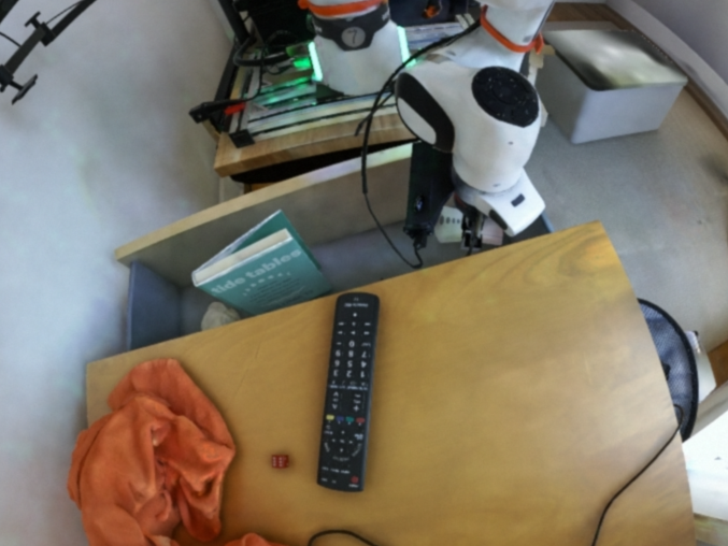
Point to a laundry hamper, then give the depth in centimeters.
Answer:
[696,399], 54.5 centimeters

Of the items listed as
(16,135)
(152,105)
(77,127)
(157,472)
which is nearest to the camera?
(157,472)

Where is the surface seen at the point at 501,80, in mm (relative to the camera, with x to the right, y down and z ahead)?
(128, -183, 286)

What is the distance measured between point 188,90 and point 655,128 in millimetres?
2173

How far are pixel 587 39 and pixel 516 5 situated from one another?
155.1 centimetres

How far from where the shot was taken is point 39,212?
0.462 meters

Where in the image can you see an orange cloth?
(156, 406)

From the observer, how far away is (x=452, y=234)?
601 mm

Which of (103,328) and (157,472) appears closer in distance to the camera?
(157,472)

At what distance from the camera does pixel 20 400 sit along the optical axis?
1.119 feet

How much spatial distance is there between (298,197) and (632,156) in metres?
1.558

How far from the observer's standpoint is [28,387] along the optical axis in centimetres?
36.4

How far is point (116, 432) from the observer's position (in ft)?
0.982

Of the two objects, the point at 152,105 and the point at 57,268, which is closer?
the point at 57,268

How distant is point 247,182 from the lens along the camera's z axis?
65.7 cm

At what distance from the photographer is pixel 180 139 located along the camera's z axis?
108.6 cm

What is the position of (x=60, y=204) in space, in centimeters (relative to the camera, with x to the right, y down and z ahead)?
(-60.3, -14.0, 52.2)

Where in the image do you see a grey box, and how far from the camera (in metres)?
(647, 84), 0.983 metres

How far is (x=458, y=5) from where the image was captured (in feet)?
1.966

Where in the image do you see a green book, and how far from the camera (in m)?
(275, 256), 0.482 m

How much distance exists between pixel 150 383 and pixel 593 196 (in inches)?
60.38
